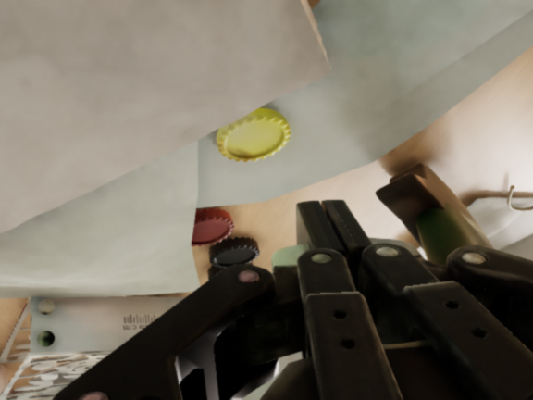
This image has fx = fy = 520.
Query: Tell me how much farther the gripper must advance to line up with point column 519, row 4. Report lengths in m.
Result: 0.036 m
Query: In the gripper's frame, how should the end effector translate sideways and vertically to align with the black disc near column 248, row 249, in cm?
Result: 1.3 cm left; 7.4 cm down
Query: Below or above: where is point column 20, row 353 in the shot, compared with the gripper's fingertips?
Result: below
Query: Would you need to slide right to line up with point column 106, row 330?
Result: nope
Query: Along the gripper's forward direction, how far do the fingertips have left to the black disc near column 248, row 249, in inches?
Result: 5.1 in
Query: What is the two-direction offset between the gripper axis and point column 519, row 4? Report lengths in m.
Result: 0.073 m right; 0.069 m up
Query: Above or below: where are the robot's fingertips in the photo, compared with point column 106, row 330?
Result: above
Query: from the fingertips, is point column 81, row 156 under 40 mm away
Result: nope
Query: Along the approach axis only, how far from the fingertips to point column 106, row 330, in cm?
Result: 13.4 cm
